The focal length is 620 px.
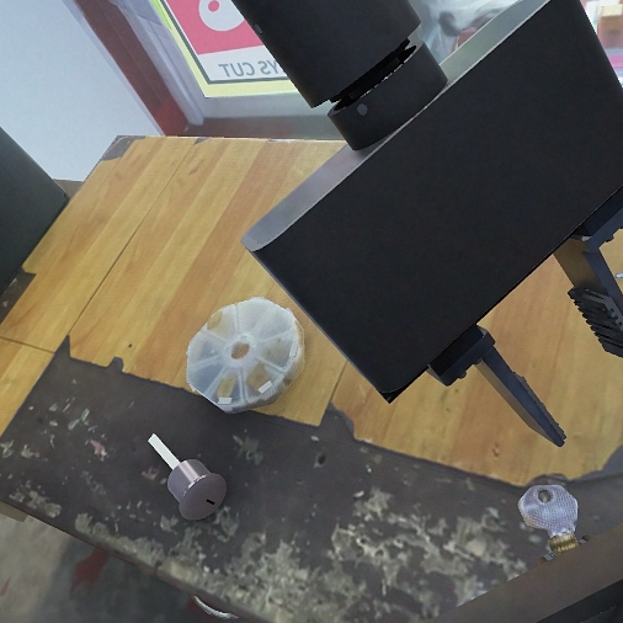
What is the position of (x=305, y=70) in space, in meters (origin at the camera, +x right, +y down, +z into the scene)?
(-0.002, -0.079, 0.200)

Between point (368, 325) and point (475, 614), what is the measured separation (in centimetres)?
9.4

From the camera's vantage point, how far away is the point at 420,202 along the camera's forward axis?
20.8 cm

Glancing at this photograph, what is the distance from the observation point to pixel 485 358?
0.241 metres

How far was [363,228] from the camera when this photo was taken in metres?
0.205

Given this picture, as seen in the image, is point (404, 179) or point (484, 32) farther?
point (484, 32)

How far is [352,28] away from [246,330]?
0.353m

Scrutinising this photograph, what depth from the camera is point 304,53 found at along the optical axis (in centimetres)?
19.6

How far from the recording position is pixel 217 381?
1.649 ft

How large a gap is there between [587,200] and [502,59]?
62 mm

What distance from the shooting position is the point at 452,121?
0.670 ft

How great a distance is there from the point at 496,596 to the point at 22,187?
715 millimetres

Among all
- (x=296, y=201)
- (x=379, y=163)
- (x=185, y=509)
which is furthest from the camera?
(x=185, y=509)

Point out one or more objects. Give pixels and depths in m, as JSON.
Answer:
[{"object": "silver key", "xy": [543, 517], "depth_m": 0.279}, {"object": "lock cylinder", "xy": [198, 495], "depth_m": 0.447}, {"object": "translucent compartment organizer", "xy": [239, 363], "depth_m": 0.504}]

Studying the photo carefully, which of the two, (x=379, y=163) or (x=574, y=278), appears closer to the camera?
(x=379, y=163)

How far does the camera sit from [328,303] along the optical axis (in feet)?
0.685

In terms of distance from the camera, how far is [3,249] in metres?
0.731

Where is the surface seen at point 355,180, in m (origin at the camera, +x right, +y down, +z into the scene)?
(0.014, -0.043, 0.200)
